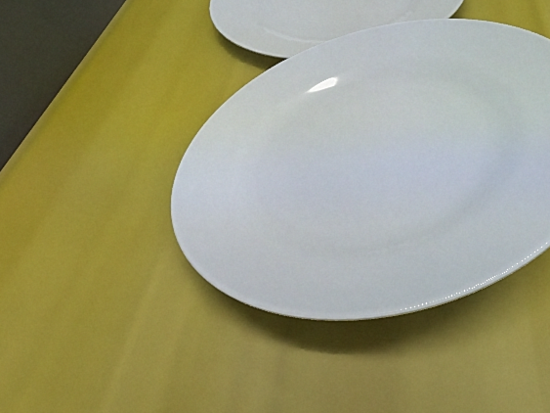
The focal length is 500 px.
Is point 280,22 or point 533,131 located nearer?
point 533,131

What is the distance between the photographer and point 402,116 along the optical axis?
179 mm

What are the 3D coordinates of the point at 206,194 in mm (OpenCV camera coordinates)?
(-25, -4, 179)

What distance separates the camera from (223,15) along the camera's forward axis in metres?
0.273

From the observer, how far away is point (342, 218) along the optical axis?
0.511 feet

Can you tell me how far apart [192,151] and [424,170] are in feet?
0.296

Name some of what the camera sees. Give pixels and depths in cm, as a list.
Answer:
- white plate (398, 117): 18.0 cm

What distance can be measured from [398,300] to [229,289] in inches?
1.85

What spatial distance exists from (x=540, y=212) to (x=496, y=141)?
0.125ft

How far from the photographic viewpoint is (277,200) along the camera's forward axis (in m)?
0.172

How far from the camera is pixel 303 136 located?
7.58 inches

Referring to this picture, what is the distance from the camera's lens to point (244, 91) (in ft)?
0.709

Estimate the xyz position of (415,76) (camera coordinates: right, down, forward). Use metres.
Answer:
(0.056, -0.051, 0.193)

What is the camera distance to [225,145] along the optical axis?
7.78 inches

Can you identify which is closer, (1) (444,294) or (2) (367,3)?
(1) (444,294)

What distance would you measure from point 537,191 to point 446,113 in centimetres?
5.2

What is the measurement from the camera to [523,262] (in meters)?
0.115

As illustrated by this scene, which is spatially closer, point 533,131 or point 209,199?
point 533,131
